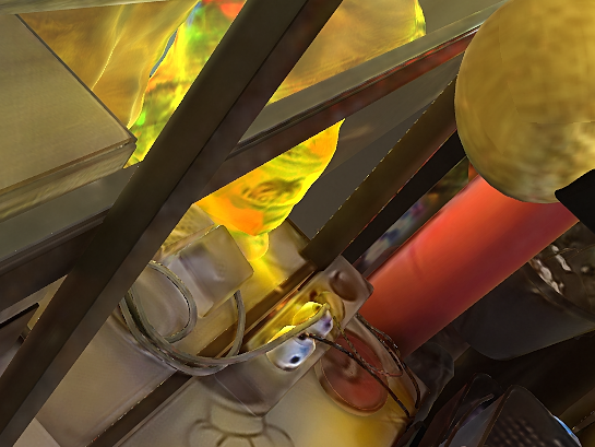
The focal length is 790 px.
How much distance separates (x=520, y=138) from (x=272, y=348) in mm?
485

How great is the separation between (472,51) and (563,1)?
0.03 metres

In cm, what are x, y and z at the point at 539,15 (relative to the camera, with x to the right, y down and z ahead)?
(5.7, -4.9, 18.8)

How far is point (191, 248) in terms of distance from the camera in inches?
26.38

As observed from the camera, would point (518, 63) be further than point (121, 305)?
No

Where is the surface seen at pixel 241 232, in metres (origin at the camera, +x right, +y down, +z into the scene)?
(-0.053, 0.008, 0.748)

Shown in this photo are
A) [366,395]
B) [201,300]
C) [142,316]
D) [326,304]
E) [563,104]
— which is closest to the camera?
[563,104]

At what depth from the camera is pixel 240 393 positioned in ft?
2.23

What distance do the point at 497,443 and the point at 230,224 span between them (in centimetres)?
37.6

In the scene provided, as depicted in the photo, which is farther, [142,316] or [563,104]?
[142,316]

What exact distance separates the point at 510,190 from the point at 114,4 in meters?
0.15

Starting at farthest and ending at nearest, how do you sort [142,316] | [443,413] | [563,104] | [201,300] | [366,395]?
[443,413], [366,395], [201,300], [142,316], [563,104]

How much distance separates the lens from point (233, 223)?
2.443 feet

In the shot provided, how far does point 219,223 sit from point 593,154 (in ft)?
1.87

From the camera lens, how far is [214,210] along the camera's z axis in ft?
2.41

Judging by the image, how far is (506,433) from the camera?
0.84 m

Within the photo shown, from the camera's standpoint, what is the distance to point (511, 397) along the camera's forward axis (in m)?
0.82

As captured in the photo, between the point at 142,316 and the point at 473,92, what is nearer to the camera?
the point at 473,92

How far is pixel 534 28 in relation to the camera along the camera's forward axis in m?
0.19

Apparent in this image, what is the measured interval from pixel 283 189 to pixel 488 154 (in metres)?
0.52

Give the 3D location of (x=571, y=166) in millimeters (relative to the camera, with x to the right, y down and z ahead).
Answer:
(66, -14, 192)

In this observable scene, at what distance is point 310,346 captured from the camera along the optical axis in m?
0.68

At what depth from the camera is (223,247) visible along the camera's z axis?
689mm
